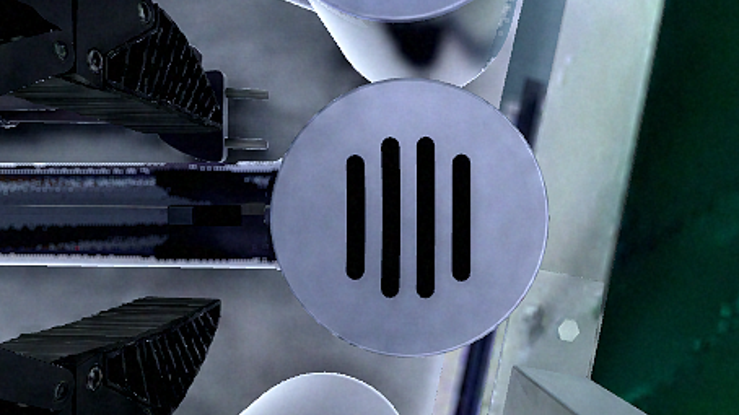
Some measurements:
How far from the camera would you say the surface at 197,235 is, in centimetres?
18.0
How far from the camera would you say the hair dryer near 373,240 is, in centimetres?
15.5
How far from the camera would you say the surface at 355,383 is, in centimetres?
22.0
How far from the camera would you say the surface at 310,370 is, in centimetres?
24.8
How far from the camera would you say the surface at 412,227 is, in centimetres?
15.4
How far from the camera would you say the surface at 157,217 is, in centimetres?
18.1
